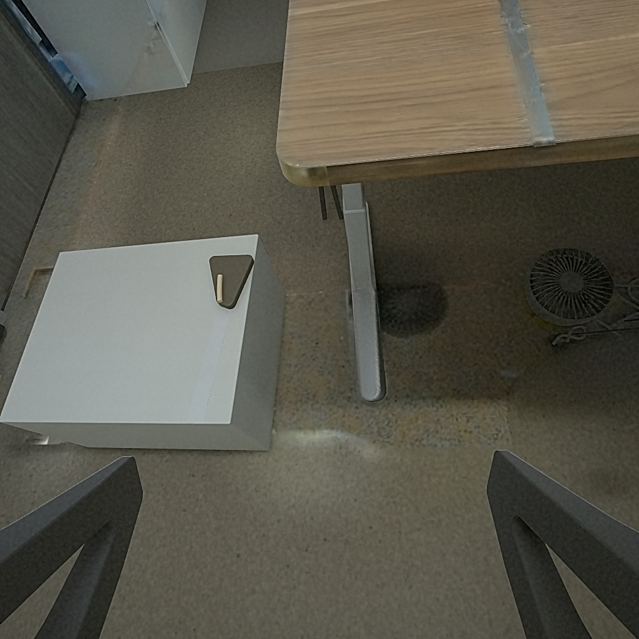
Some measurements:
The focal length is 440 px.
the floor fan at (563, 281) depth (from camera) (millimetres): 1123
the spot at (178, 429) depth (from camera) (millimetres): 930
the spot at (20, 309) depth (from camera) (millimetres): 1465
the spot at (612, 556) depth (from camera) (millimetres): 65
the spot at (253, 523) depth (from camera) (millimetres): 1063
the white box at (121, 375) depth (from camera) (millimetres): 941
